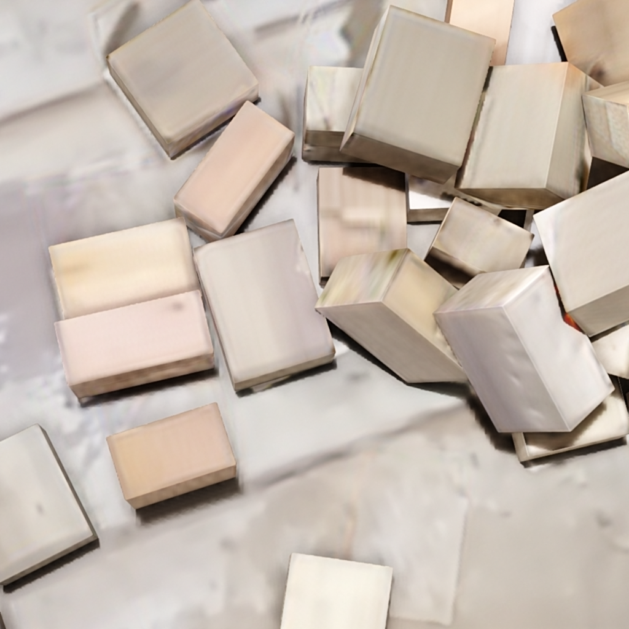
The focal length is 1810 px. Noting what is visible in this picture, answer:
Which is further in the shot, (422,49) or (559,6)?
(559,6)

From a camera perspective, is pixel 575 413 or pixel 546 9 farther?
pixel 546 9

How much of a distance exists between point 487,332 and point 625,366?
33 mm

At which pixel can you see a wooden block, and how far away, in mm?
(179, 346), 412 mm

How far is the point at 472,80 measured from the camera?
40.5cm

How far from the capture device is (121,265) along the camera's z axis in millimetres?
426

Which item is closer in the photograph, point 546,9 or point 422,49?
point 422,49

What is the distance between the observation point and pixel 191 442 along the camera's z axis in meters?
0.40

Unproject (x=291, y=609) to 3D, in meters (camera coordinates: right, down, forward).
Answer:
(-0.005, 0.068, 0.417)

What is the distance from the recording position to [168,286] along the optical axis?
426 mm

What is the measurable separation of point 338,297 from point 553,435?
0.06m

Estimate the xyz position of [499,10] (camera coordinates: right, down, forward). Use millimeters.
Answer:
(44, -73, 435)

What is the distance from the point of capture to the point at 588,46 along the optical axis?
1.396 ft

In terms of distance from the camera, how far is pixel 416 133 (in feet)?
1.32

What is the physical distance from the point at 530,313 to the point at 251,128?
0.08m

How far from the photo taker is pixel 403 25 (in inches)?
15.93

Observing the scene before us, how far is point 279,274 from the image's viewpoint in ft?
1.40

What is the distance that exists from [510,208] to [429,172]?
2.7 centimetres
